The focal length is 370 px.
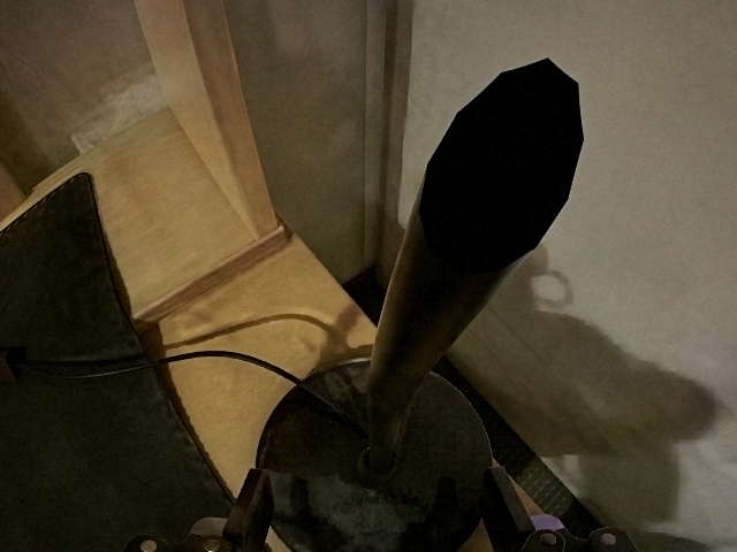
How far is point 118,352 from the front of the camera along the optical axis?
0.19 metres

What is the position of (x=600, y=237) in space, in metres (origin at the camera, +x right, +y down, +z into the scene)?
(0.295, -0.049, 0.408)

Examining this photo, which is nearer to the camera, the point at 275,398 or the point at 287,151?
the point at 275,398

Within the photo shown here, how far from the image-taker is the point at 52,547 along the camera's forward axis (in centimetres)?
12.9

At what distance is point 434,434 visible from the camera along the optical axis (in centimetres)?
17.2

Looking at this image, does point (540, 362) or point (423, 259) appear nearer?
point (423, 259)

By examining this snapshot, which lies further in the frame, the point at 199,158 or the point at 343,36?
the point at 343,36

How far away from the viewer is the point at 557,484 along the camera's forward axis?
800 millimetres

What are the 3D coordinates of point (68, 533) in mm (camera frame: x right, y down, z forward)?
(-188, 161, 138)

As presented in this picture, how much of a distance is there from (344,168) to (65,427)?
629mm

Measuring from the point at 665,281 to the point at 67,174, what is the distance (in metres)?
0.68

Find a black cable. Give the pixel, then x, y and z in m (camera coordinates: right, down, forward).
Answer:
(9, 363), at (-0.245, 0.060, 0.164)

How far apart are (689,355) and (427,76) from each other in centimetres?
54.5

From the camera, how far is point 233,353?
155mm

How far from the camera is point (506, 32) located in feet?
1.16

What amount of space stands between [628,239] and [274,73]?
512 millimetres

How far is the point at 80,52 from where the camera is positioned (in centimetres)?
26.1

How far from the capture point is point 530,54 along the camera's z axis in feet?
1.14
